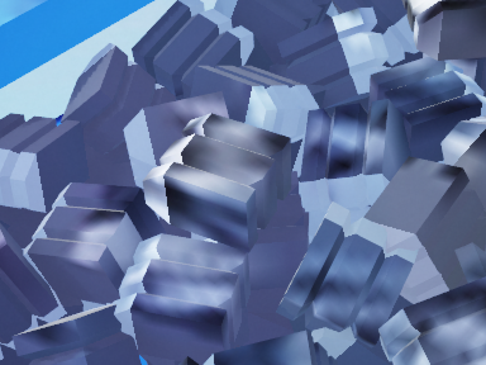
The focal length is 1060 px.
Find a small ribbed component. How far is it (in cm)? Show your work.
Position in the image: (238, 198)
Endpoints: (162, 156), (282, 200)
Apparent size = √((282 − 162)² + (200 − 156)²) = 128 px
True size ≈ 2.5 cm
Distance = focal length × true size ÷ apparent size = 1060 × 2.5 ÷ 128 = 20.7 cm
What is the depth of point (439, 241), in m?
0.203
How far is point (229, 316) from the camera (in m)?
0.195
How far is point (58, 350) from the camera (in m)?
0.185
